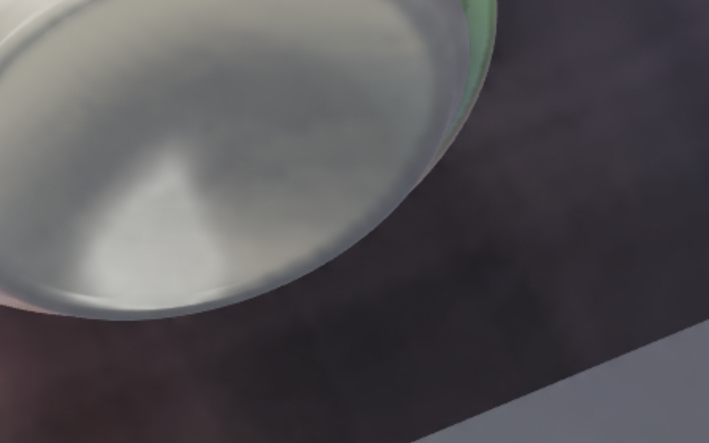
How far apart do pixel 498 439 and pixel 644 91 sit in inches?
5.53

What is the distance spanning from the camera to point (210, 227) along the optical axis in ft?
0.643

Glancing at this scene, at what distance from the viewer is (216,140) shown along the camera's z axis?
0.192 meters

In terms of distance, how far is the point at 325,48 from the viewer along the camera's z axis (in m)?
0.184

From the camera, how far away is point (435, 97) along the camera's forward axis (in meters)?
0.184

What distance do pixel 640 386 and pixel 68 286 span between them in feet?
0.219

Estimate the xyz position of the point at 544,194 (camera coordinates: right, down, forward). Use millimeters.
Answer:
(28, -4, 273)

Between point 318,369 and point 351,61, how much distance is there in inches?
3.50

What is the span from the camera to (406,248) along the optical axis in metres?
0.273

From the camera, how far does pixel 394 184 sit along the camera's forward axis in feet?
0.634

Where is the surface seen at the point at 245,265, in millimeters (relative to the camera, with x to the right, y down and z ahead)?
(-11, 5, 198)

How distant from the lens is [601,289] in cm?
26.4

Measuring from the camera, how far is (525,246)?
0.270 metres

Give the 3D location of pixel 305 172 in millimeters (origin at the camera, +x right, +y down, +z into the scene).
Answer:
(-5, -5, 195)

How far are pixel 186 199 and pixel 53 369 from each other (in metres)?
0.086

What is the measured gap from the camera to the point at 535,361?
10.26 inches
